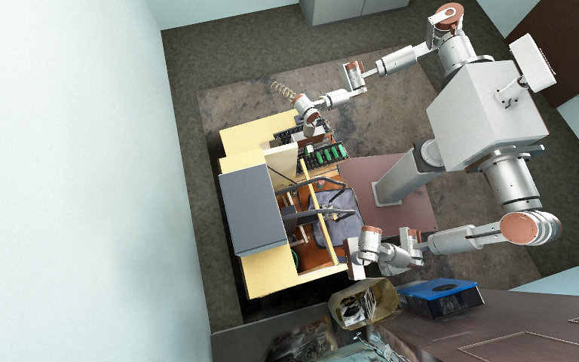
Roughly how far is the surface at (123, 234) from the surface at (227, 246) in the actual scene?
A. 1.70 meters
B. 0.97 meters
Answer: B
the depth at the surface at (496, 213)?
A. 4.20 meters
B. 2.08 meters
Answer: B
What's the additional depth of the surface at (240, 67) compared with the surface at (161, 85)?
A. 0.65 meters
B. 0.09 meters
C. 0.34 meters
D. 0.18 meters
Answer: C
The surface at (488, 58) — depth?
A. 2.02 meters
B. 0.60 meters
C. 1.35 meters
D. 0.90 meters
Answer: D
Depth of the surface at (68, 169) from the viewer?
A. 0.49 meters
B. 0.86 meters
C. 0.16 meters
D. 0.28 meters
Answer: B
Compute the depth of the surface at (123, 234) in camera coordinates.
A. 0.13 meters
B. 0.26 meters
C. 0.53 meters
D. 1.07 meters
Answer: D
